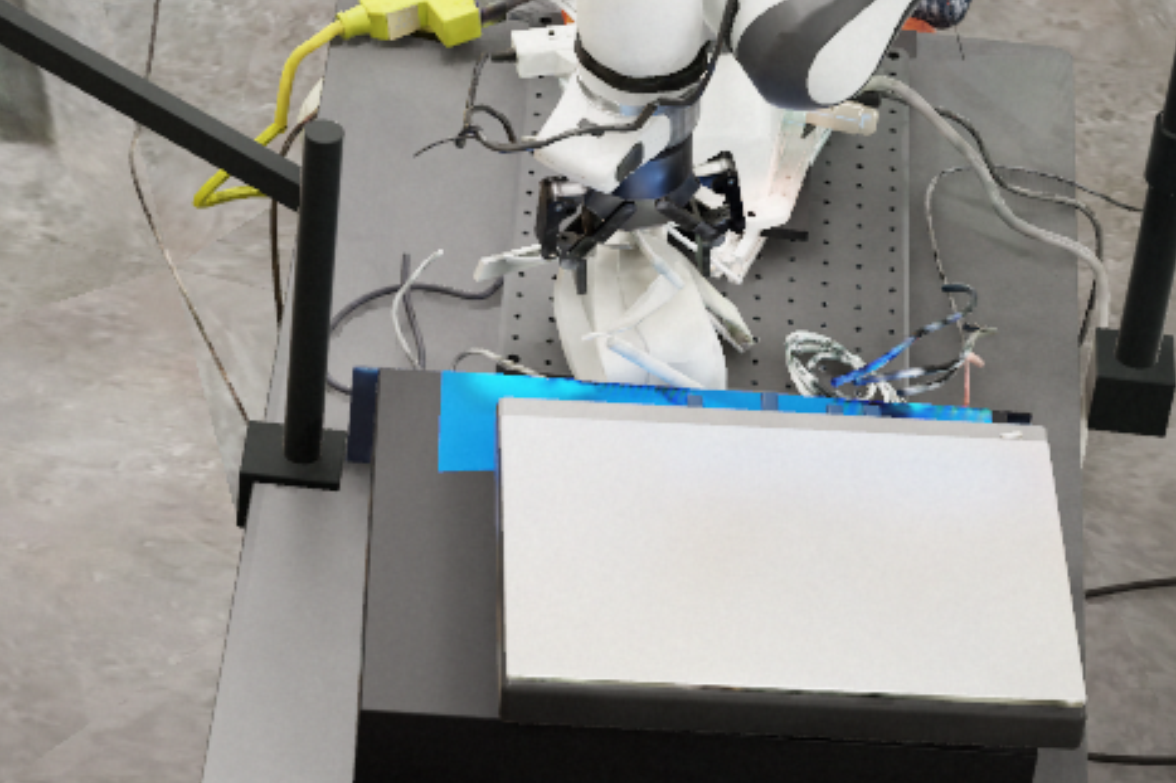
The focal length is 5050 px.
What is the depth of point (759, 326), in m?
3.756
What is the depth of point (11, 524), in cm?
467.7
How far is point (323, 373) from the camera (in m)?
3.551
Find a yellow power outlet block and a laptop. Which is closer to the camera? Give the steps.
Yellow power outlet block: pixel (391, 8), depth ≈ 399.2 cm
Laptop: pixel (655, 529), depth ≈ 339.3 cm
Comparison: 339.3 < 399.2
Answer: laptop
